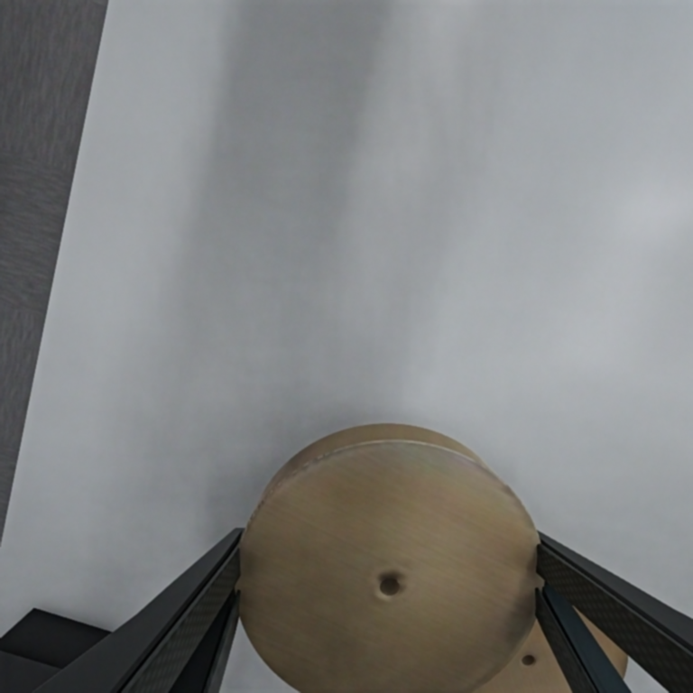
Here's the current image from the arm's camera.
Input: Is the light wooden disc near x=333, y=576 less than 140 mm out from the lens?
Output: yep
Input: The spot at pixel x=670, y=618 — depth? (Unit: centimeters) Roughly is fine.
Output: around 5 cm
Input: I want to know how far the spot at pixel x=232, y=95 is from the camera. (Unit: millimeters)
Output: around 99 mm
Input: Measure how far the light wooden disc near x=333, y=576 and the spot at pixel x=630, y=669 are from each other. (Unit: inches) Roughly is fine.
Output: around 7 in
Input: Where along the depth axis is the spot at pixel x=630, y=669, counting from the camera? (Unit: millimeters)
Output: around 123 mm
